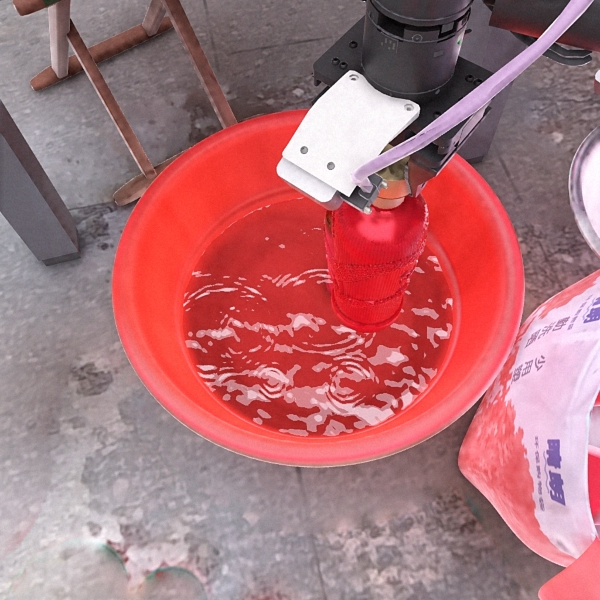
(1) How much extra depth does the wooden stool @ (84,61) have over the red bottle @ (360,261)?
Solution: 32.2 cm
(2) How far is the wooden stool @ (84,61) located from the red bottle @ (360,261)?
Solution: 56.2 cm
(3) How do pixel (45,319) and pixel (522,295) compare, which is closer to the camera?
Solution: Pixel (522,295)
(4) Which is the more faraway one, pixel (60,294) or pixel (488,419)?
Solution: Pixel (60,294)
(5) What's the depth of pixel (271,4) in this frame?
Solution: 112.6 cm
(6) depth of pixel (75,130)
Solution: 98.6 cm
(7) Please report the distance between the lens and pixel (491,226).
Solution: 68.5 cm
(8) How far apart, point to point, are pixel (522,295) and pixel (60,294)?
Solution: 60.5 cm
